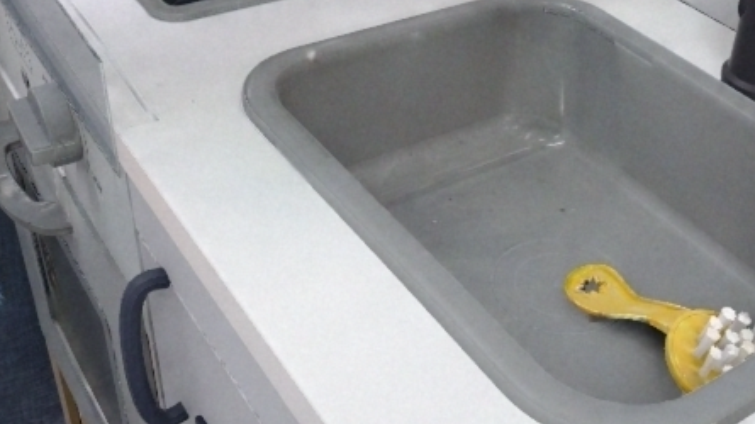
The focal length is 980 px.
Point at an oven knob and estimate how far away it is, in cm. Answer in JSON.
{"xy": [53, 141], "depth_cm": 46.3}
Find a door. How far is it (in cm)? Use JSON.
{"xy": [204, 409], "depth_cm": 41.8}
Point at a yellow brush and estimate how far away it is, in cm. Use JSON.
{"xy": [711, 340], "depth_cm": 35.2}
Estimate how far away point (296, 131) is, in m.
0.369
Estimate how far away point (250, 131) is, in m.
0.376
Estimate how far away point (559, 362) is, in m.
0.376
